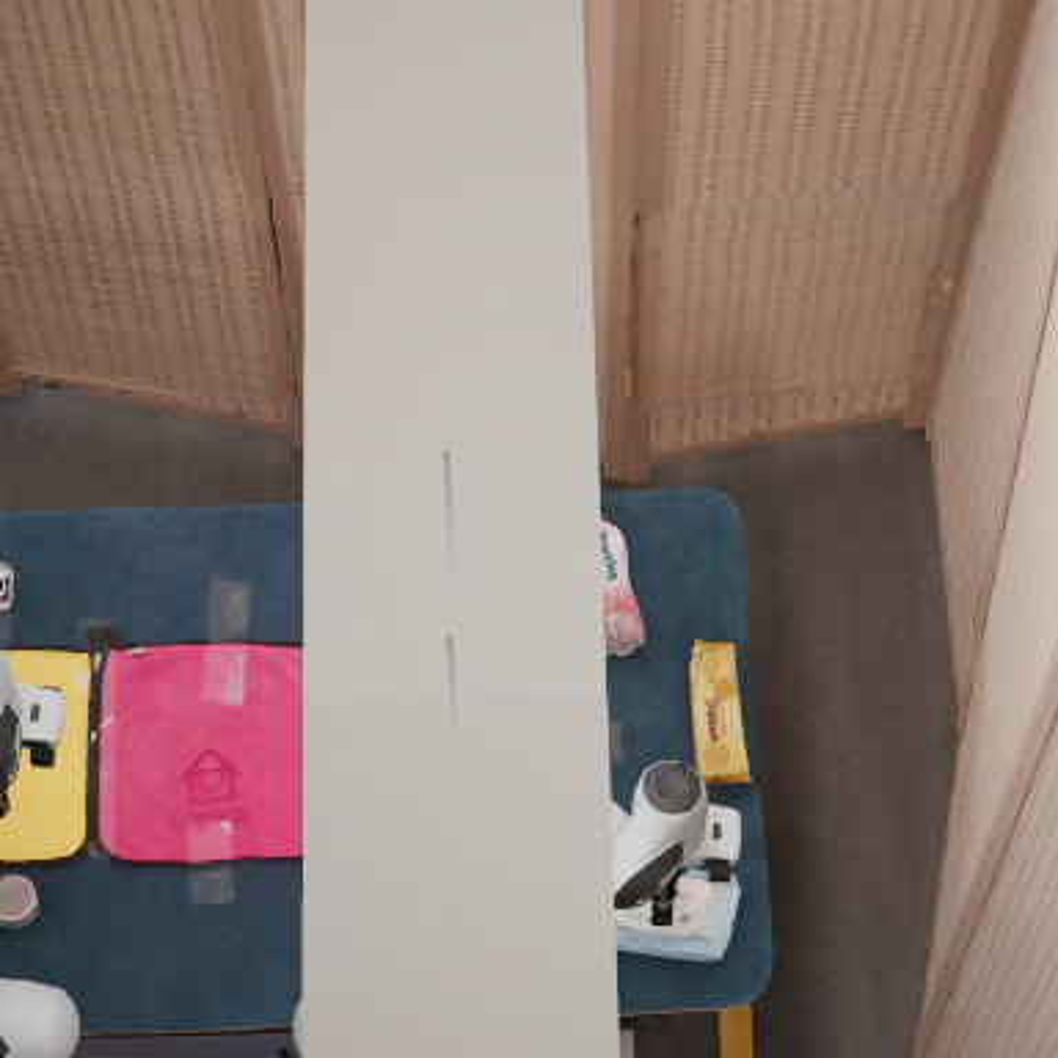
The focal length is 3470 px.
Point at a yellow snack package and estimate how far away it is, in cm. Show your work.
Position in the image: (720, 764)
Endpoints: (706, 642), (724, 782)
Apparent span = √((724 - 706)² + (782 - 642)²) = 141 px
Physical span ≈ 19.3 cm
Depth = focal length · physical span / apparent span = 3470 · 19.3 / 141 = 475.0 cm
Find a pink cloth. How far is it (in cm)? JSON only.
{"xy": [188, 712], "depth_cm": 446.9}
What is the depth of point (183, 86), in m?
4.476
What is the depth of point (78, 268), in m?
5.001
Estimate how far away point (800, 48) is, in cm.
436.7
